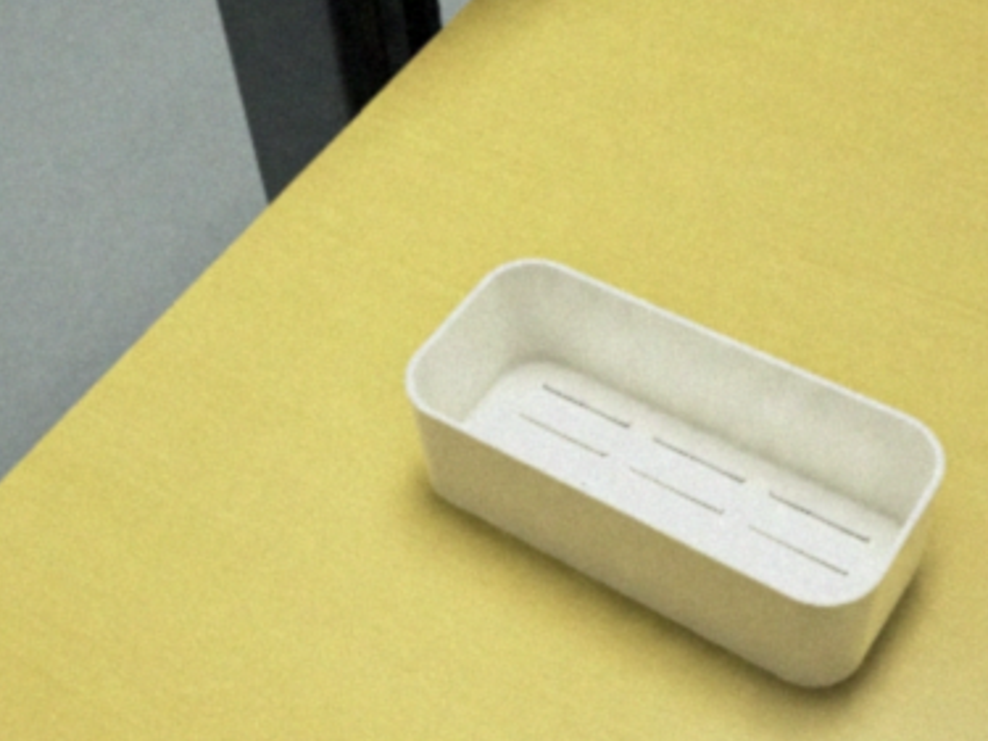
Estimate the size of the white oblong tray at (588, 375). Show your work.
Real size: about 16.1 cm
Edges: (436, 329), (908, 580)
Size in the image = sqrt((908 - 436)^2 + (580 - 329)^2) = 535 px
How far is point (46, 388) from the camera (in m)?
1.511
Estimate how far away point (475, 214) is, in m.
0.612
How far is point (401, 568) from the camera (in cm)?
50.6
